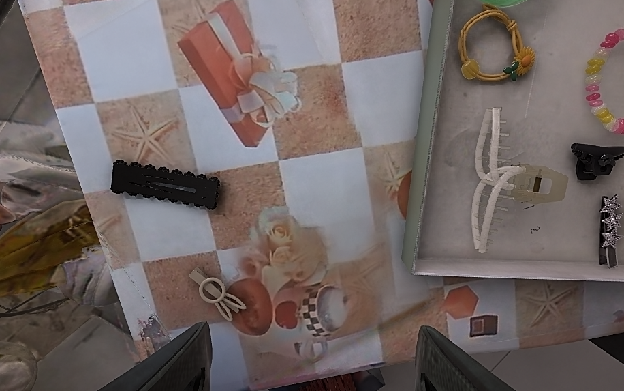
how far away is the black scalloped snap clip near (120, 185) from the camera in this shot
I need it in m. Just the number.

0.246

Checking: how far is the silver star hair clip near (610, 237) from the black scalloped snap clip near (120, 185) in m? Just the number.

0.411

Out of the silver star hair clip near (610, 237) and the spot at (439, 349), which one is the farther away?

silver star hair clip near (610, 237)

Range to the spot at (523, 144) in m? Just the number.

0.252

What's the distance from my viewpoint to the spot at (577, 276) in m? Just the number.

0.250

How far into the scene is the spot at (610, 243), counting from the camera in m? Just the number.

0.263

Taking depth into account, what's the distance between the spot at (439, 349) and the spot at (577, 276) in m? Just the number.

0.255

